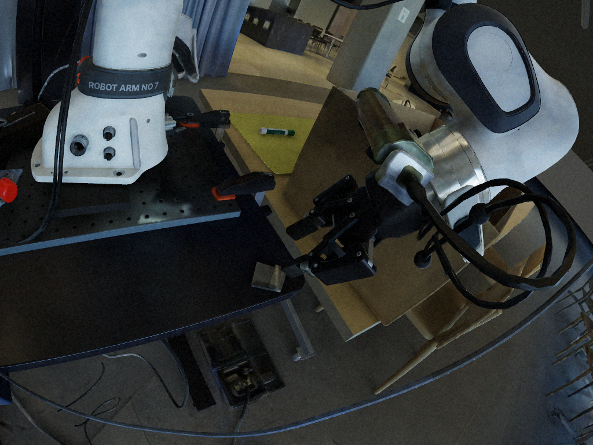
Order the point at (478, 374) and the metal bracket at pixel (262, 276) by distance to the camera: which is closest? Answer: The metal bracket at pixel (262, 276).
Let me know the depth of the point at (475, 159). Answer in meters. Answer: About 0.199 metres.
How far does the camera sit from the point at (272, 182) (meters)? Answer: About 0.462 metres.
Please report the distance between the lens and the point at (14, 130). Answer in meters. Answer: About 0.289 metres.
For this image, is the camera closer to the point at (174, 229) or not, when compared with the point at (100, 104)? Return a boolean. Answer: False
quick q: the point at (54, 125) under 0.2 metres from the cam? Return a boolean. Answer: False
